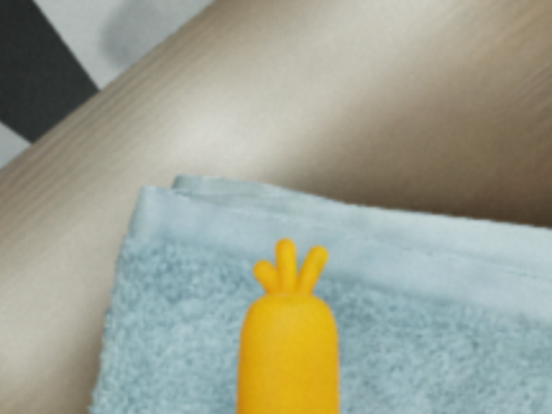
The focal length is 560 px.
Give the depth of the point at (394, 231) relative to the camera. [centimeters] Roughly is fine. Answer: 16 cm.
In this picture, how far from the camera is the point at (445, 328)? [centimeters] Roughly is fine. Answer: 16 cm.
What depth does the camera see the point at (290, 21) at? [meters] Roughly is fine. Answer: 0.20 m.
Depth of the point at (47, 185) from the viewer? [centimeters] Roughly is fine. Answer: 18 cm.
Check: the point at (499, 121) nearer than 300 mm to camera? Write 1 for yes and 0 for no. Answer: 1
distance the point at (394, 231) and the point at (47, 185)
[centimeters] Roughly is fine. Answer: 11 cm.
